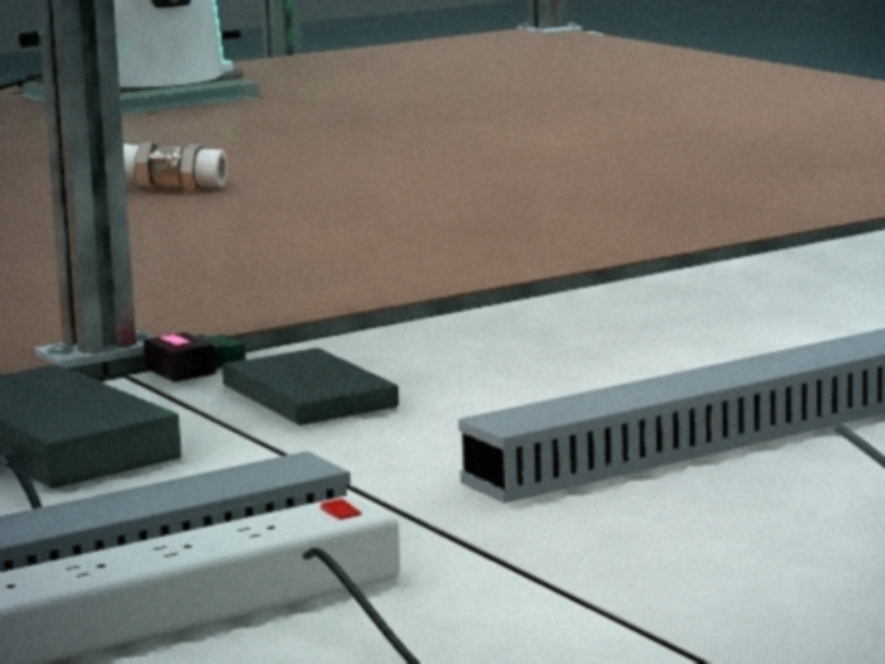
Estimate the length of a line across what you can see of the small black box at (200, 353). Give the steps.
Actual size ≈ 7.0 cm
Edge pixels: (146, 362), (245, 346)
Apparent size = sqrt((245 - 146)^2 + (362 - 346)^2) = 100 px
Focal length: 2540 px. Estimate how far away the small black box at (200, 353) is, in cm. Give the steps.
Distance from the camera = focal length * actual size / apparent size = 2540 * 7.0 / 100 = 177.8 cm
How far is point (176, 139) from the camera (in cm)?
260.5
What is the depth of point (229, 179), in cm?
238.8
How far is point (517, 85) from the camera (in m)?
2.900
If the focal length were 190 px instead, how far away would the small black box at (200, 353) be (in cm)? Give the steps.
Distance from the camera = focal length * actual size / apparent size = 190 * 7.0 / 100 = 13.3 cm
